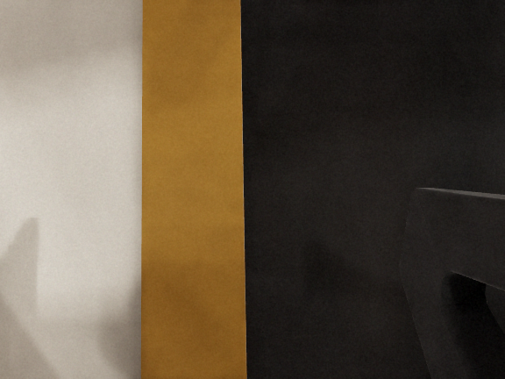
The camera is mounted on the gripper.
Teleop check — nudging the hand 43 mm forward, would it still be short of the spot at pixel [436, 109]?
Yes.
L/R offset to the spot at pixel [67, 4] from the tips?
For the spot at pixel [67, 4]: 2.5 cm to the left.
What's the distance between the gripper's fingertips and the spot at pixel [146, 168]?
It measures 1.9 cm.
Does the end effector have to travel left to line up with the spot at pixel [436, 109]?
No.
